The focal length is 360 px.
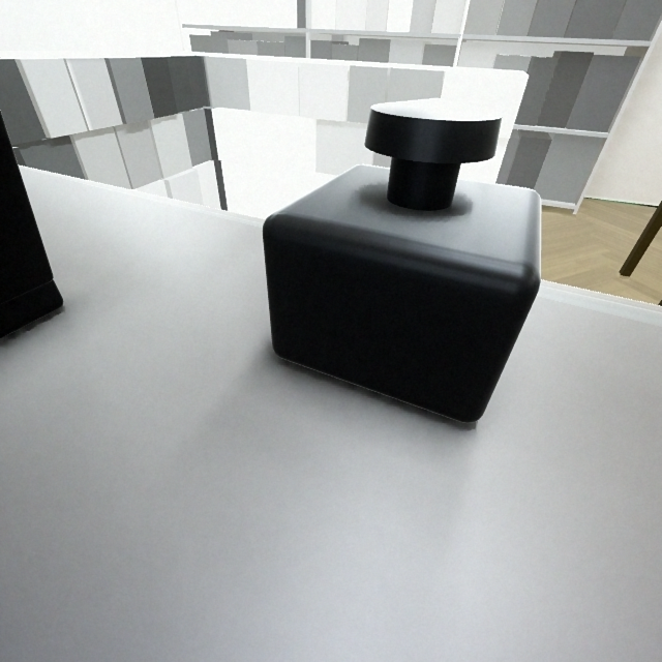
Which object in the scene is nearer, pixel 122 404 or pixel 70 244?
pixel 122 404

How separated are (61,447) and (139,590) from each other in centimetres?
5.3

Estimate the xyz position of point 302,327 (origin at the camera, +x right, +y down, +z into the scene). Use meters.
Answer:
(-0.010, -0.001, 0.124)

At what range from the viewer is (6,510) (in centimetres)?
9.5

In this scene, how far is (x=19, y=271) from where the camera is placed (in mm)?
141

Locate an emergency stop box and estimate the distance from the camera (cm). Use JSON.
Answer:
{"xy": [448, 264], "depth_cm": 9.1}

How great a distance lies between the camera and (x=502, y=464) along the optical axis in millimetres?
110

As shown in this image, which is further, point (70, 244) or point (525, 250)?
point (70, 244)

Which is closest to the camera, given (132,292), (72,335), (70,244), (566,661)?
(566,661)

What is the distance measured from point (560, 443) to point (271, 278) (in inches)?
4.23

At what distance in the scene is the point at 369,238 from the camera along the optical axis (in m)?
0.098

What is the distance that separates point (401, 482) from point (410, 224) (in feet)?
0.244

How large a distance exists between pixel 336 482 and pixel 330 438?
0.59 inches

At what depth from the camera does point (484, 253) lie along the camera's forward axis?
0.299 ft

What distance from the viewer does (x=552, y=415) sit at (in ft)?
0.413

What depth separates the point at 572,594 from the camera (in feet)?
0.276

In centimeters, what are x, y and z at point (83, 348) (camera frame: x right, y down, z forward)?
(-10.0, 0.7, 14.6)

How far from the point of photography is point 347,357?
4.84 inches
